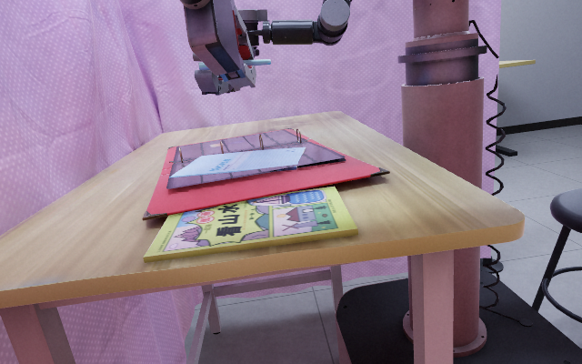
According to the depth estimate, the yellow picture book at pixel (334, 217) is 41 cm from the camera.
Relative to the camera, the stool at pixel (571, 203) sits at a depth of 105 cm.
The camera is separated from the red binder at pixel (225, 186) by 56 cm.
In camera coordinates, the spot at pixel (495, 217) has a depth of 38 cm.
